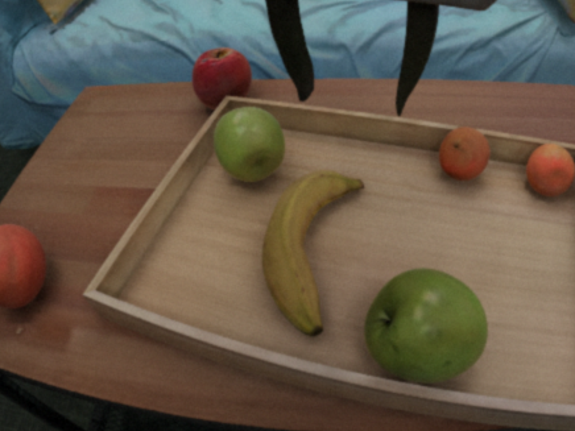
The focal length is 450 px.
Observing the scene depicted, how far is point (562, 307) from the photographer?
1.069ft

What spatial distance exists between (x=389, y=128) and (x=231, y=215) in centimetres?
19.0

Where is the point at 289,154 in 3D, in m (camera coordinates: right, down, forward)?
(0.002, -0.066, 0.487)

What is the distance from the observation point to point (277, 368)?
0.302m

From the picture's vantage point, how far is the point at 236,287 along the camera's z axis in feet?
1.246

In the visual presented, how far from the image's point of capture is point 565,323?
316 millimetres

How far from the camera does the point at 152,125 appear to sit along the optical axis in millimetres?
554

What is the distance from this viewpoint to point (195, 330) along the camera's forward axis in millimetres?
318

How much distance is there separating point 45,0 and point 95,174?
23.74 inches

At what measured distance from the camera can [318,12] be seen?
0.779 meters

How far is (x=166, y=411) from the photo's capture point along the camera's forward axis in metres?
0.312

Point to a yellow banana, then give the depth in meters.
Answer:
(293,211), 0.385 meters

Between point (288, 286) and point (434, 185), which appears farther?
point (434, 185)

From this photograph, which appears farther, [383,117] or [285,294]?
[383,117]

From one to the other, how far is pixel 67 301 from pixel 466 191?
1.301 feet

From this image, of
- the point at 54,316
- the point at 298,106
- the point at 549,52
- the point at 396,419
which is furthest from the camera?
the point at 549,52

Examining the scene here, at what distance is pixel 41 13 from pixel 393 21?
0.874 metres

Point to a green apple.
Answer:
(437, 332)

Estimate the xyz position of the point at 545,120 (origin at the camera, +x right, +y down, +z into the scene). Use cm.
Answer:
(32.1, -11.0, 49.0)

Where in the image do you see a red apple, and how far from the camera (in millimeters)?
(232, 67), 510 millimeters
